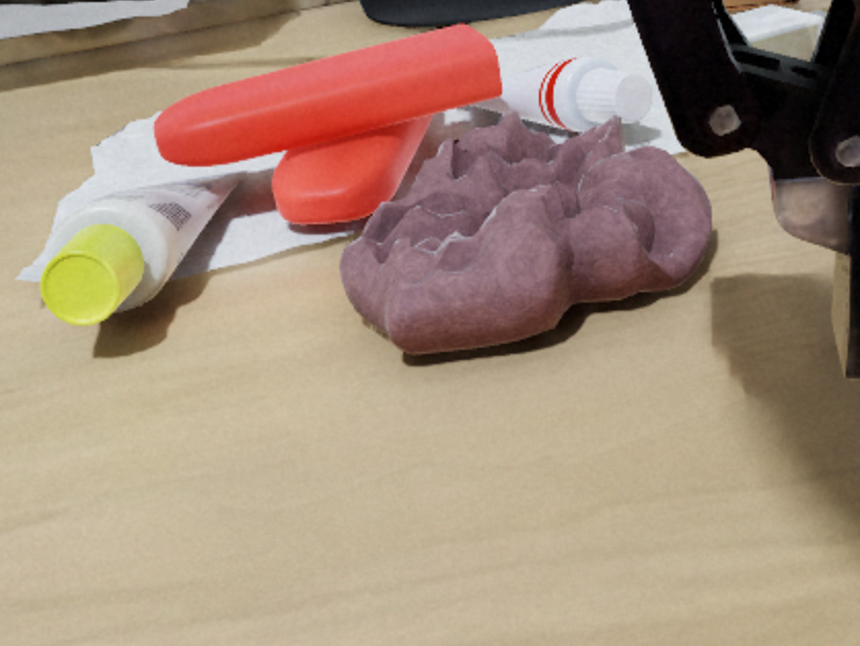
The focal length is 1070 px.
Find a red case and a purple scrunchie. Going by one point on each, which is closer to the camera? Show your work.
Red case: pixel (299, 110), depth ≈ 33.2 cm
Purple scrunchie: pixel (420, 262), depth ≈ 25.4 cm
Comparison: 25.4 < 33.2
Answer: purple scrunchie
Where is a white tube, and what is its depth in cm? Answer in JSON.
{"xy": [161, 241], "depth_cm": 29.4}
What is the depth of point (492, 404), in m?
0.235
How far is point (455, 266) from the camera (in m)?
0.253
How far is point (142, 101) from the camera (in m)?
0.513
